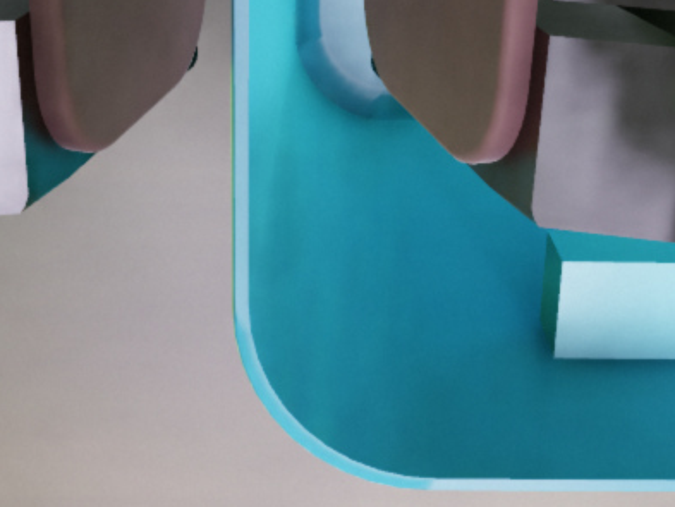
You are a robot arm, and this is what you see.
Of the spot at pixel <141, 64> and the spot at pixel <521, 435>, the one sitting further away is the spot at pixel <521, 435>.
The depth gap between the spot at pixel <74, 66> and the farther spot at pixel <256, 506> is 19.6 cm.
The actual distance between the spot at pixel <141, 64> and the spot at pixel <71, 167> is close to 1.1 cm.
